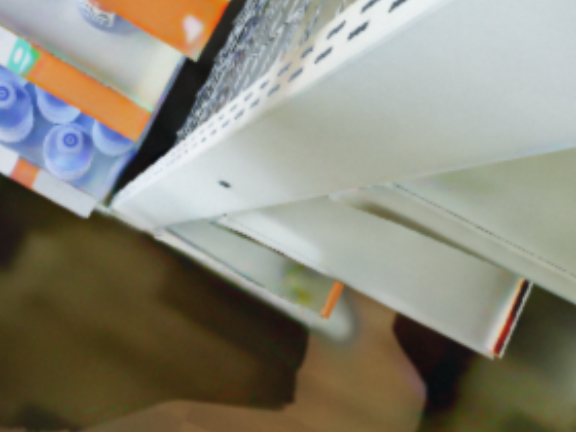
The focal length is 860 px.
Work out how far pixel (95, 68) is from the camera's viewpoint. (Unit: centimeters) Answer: Along the camera's viewing axis, pixel (95, 68) is 74.8 centimetres out.
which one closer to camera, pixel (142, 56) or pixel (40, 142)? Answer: Out of pixel (142, 56) and pixel (40, 142), closest to the camera is pixel (142, 56).
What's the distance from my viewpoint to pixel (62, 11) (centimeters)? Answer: Pixel (62, 11) is at a depth of 74.3 centimetres.
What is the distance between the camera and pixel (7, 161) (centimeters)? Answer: The camera is separated from pixel (7, 161) by 119.2 centimetres.
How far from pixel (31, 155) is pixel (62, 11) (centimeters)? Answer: The vector from pixel (62, 11) to pixel (31, 155) has a length of 48.7 centimetres.
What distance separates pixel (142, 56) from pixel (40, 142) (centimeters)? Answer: Pixel (142, 56) and pixel (40, 142) sit about 49.0 centimetres from each other.
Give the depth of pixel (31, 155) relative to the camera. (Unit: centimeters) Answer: The range from the camera to pixel (31, 155) is 119.2 centimetres.
